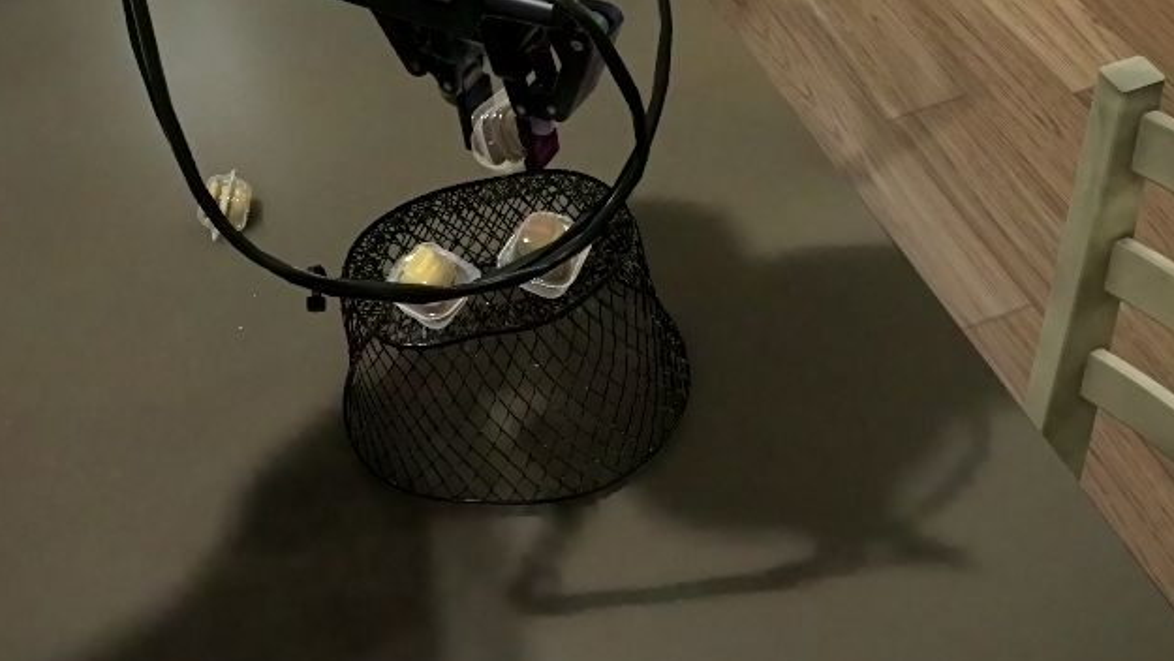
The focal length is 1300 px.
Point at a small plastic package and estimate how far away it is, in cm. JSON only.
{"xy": [500, 149], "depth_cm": 63.8}
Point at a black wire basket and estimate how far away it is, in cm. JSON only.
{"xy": [630, 220], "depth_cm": 66.6}
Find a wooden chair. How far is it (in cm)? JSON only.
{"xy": [1105, 278], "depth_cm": 87.6}
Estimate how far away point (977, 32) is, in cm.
232.7
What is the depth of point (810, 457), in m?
0.680
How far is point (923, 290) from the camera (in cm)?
74.9
